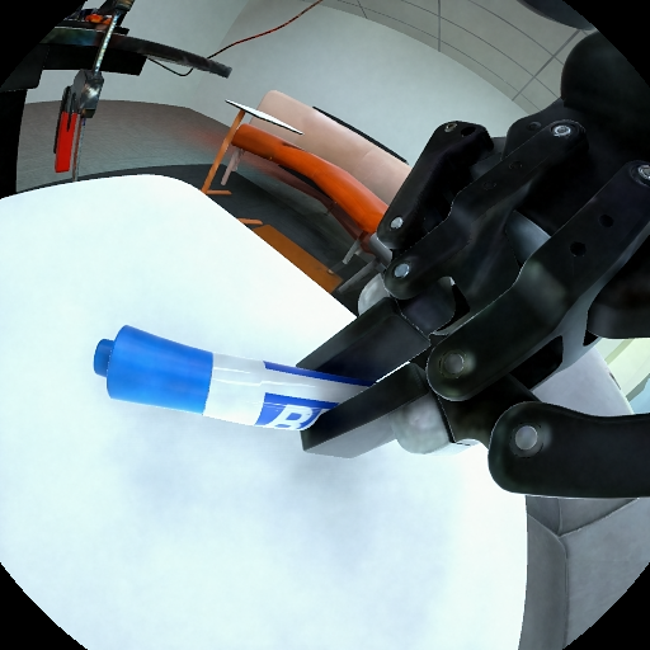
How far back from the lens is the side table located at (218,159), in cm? About 123.9 cm
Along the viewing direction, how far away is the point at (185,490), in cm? About 6.6 cm
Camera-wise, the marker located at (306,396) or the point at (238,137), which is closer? The marker located at (306,396)
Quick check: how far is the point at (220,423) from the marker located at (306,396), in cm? About 4.3 cm
